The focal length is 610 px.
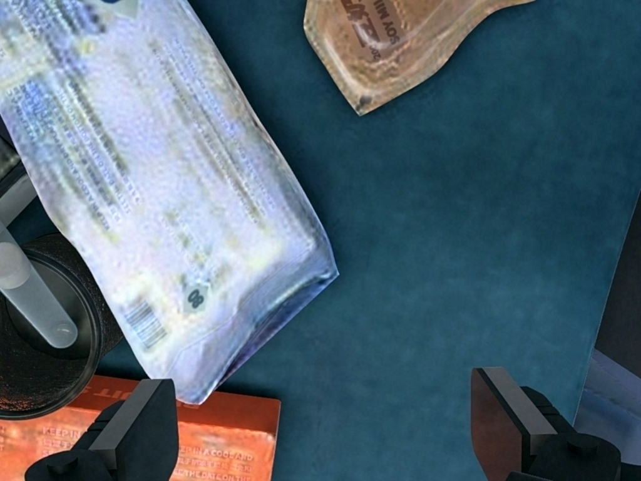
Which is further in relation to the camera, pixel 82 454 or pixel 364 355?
pixel 364 355

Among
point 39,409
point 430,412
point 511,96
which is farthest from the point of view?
point 430,412

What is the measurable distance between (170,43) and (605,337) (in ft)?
1.245

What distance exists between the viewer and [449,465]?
417mm

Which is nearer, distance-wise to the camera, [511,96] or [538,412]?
[538,412]

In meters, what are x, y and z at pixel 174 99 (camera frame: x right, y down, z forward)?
(-0.078, -0.075, 0.322)

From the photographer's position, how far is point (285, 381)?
0.404 metres

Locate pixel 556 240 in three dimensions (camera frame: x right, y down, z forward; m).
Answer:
(0.155, 0.000, 0.397)

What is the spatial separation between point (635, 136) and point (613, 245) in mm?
71

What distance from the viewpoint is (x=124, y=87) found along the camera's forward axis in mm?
316

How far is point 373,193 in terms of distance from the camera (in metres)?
0.388

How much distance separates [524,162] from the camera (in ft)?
1.275

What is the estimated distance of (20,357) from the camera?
37.1 cm

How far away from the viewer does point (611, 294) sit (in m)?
0.474

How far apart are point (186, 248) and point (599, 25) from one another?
0.287m

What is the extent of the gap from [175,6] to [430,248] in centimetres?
21.1

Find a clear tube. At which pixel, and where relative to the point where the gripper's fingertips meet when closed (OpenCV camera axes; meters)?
[14,286], offset (-0.144, -0.020, 0.131)

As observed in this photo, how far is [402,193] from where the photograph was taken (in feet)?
1.275
